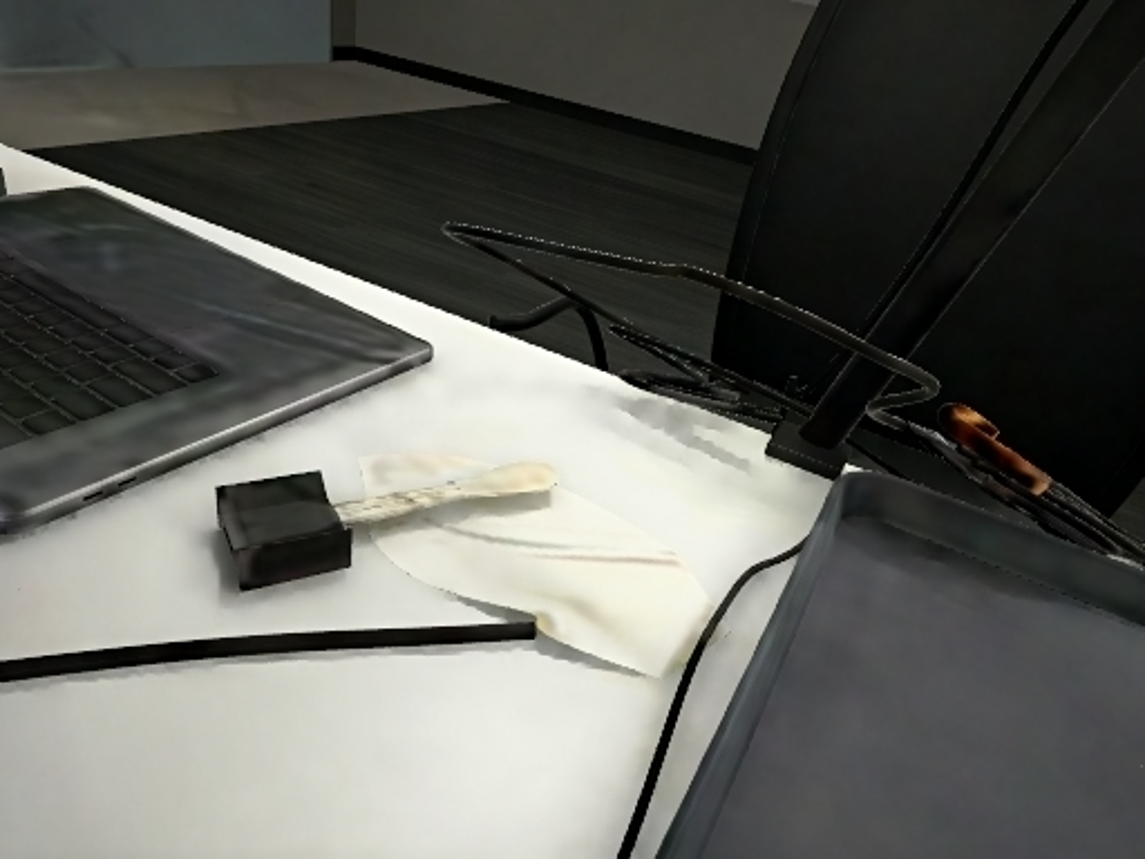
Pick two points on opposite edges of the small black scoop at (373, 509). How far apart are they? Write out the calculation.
Physical size ≈ 15.1 cm
Opposite edges: (228, 539), (556, 473)
Size in the image = √((556 - 228)² + (539 - 473)²) = 335 px
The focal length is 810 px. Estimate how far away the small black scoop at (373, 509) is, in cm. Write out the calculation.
Depth = focal length · physical size / size in the image = 810 · 15.1 / 335 = 36.5 cm
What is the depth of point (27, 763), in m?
0.242
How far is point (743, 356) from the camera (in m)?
1.018
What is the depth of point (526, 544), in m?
0.363
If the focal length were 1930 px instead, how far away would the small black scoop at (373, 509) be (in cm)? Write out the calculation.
Depth = focal length · physical size / size in the image = 1930 · 15.1 / 335 = 87.0 cm
